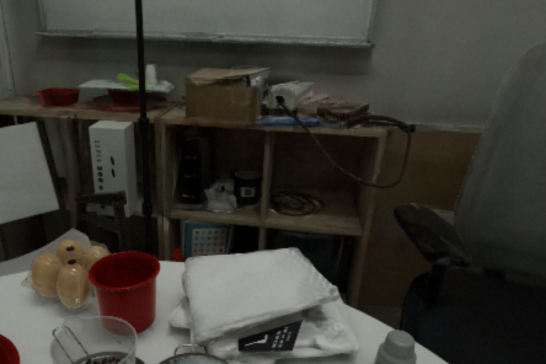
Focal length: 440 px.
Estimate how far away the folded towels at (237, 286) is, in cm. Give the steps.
Actual size ≈ 17.0 cm
Endpoints: (189, 301), (313, 265)
Apparent size = √((313 - 189)² + (301 - 265)²) = 129 px
Depth = focal length · actual size / apparent size = 440 · 17.0 / 129 = 58.0 cm
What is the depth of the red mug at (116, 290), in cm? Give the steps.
Actual size ≈ 7.7 cm
Endpoints: (94, 289), (156, 294)
Apparent size = √((156 - 94)² + (294 - 289)²) = 62 px
Depth = focal length · actual size / apparent size = 440 · 7.7 / 62 = 54.6 cm
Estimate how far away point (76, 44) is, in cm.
169.6
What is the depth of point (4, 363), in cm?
47.2
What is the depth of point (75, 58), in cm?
171.8
